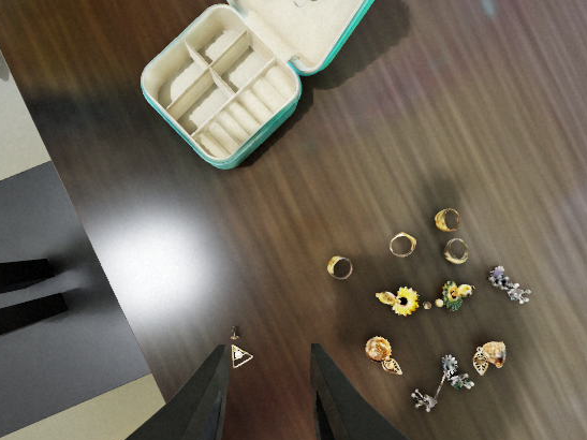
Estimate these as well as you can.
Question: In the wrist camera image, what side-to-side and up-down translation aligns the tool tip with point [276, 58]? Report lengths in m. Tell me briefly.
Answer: The move is 0.005 metres right and 0.120 metres up.

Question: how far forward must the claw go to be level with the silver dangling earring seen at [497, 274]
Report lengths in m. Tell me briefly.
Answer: Roughly 0.124 metres ahead of the tips.

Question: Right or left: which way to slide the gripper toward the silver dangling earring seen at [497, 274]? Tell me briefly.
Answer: Right!

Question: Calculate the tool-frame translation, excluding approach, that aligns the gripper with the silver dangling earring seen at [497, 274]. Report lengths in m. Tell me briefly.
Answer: The gripper should go 0.189 metres right and 0.043 metres down.

